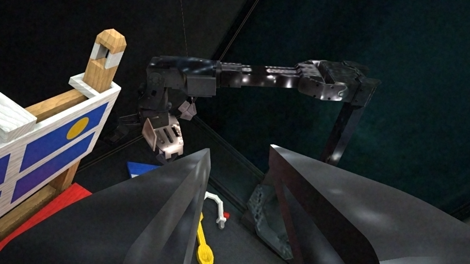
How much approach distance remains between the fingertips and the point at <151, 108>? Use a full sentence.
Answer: Looking down the gripper's axis, the fingertips are behind the point at <151, 108> by 32.6 centimeters.
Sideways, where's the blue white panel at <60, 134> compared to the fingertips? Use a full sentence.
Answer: In the left-right direction, the blue white panel is displaced from the claw by 14.9 centimeters left.
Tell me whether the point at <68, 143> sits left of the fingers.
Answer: yes
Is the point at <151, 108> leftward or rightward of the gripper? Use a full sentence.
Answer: In the photo, the point at <151, 108> is found to the left of the gripper.
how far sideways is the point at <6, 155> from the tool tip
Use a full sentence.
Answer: In the left-right direction, the point at <6, 155> is displaced from the claw by 15.4 centimeters left.
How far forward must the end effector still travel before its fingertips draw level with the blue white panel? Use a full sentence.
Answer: In the gripper's forward direction, the gap from the tips to the blue white panel measures 10.2 centimeters.
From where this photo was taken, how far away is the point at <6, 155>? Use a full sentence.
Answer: Relative to the camera, the point at <6, 155> sits at a depth of 17.8 centimeters.
